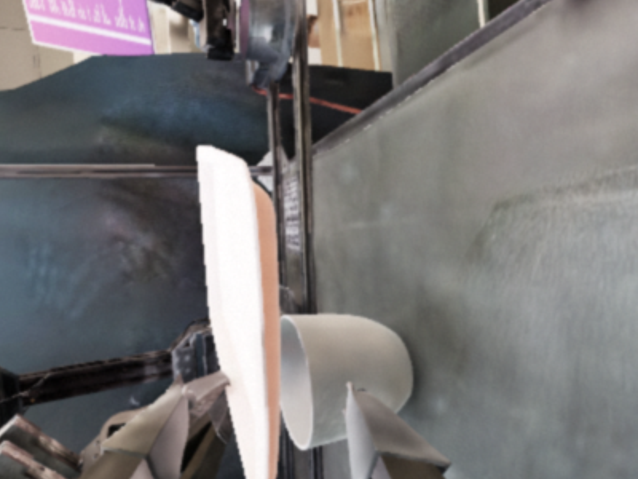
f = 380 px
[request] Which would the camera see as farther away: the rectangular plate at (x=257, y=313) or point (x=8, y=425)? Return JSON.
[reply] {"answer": "point (x=8, y=425)"}
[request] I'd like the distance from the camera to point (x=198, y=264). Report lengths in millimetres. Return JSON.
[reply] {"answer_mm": 789}
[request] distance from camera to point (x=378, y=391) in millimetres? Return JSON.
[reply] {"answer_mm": 319}
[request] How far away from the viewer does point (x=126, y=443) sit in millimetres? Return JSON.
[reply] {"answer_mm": 79}
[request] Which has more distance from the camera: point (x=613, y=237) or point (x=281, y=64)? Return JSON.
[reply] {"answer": "point (x=281, y=64)"}
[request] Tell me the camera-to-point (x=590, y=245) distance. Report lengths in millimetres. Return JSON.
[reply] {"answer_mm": 213}
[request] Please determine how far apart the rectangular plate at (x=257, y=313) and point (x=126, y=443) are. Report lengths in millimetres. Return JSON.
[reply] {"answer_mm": 46}
